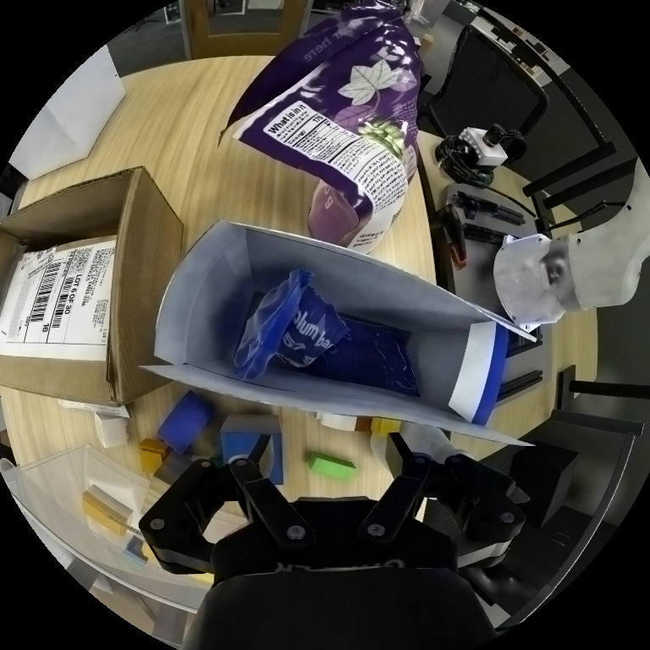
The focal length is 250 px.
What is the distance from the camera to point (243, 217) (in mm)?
232

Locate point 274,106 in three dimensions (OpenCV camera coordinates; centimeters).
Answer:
(-3.8, -16.4, 13.0)

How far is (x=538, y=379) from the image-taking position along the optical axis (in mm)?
367

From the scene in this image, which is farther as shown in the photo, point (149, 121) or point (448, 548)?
point (149, 121)

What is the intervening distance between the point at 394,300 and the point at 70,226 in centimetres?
32.2

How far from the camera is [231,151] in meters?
0.231

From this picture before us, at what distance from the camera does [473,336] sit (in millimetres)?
139

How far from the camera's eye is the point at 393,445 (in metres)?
0.133

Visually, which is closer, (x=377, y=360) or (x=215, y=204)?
(x=377, y=360)

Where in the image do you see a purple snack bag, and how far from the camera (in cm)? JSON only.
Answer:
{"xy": [360, 198], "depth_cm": 14.3}

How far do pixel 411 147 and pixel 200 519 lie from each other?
285mm

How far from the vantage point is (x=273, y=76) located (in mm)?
116

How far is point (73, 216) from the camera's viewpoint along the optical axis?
0.415ft

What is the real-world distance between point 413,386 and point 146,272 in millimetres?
237

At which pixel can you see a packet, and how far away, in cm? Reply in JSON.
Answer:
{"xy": [268, 329], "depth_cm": 9.6}

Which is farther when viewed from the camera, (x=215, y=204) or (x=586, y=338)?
(x=586, y=338)

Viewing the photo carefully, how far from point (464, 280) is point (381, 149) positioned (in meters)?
0.282

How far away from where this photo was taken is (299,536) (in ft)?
0.182

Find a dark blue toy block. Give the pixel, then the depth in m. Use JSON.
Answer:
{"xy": [184, 421], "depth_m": 0.185}

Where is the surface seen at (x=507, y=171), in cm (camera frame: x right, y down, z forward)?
(49.4, -41.6, 44.2)
